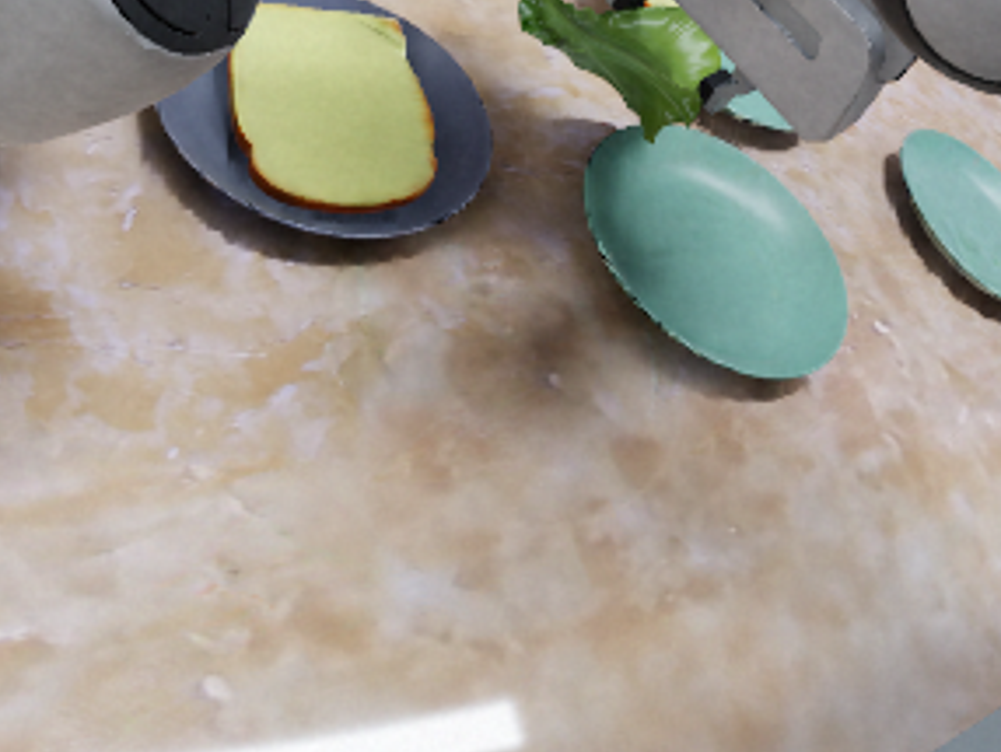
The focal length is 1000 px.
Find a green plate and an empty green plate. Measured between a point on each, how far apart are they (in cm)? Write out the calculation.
Green plate: at (999, 264), depth ≈ 72.0 cm
Empty green plate: at (729, 253), depth ≈ 57.5 cm
Gap across the image ≈ 25.4 cm
Depth gap = 72.0 - 57.5 = 14.5 cm
Total distance = √(gap across the image² + depth gap²) = √(25.4² + 14.5²) = 29.2 cm
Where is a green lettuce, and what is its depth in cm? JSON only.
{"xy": [635, 54], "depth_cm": 50.4}
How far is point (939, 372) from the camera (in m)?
0.610
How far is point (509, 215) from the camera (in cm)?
52.0
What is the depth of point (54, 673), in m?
0.302
